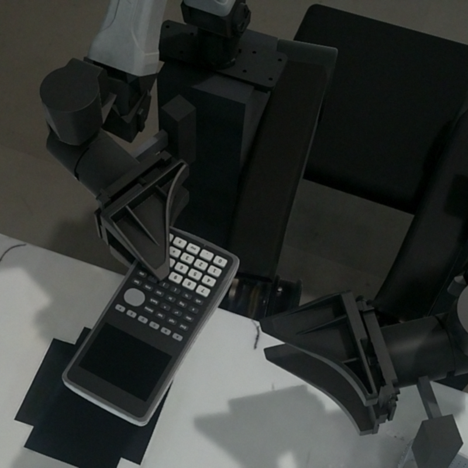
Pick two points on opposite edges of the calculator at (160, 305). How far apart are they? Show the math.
Real size ≈ 18.8 cm
Edges: (100, 406), (201, 238)
Size in the image = √((201 − 100)² + (406 − 238)²) = 196 px
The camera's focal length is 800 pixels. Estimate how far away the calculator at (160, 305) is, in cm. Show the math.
Distance = focal length × real size ÷ size in the image = 800 × 18.8 ÷ 196 = 76.7 cm
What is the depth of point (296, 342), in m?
0.716
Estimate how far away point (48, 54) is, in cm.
217.1
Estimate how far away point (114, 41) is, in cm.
83.5
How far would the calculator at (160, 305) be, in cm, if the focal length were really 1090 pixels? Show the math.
Distance = focal length × real size ÷ size in the image = 1090 × 18.8 ÷ 196 = 104.6 cm
